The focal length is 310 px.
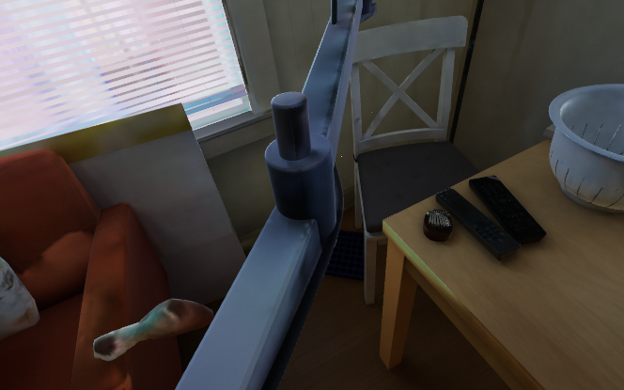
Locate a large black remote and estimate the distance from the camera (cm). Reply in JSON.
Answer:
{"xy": [491, 194], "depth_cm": 62.5}

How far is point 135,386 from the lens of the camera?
0.58 m

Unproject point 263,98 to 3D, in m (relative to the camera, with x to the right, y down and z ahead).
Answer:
(-0.171, -0.342, 1.081)

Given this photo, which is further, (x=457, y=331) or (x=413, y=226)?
(x=457, y=331)

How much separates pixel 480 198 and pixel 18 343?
1.21 m

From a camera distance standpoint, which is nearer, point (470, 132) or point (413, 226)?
point (413, 226)

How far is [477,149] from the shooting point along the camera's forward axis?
156.8cm

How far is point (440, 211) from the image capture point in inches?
23.99

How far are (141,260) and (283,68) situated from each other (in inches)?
30.39

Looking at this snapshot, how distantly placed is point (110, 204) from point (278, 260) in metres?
1.07

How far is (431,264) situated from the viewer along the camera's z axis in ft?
1.82

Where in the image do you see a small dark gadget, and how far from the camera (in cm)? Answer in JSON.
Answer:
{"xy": [433, 218], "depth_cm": 60.3}

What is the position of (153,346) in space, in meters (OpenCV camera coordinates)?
(-0.388, 0.369, 0.756)

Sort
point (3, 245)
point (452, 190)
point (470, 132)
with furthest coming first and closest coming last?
1. point (470, 132)
2. point (3, 245)
3. point (452, 190)

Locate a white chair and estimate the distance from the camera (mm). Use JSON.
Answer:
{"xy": [400, 177], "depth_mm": 1086}

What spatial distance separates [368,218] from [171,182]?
0.65 meters

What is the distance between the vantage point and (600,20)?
37.33 inches

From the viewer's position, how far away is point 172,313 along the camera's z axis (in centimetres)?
53.1

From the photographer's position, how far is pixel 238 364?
7.7 cm

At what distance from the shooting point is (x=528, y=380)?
17.03 inches
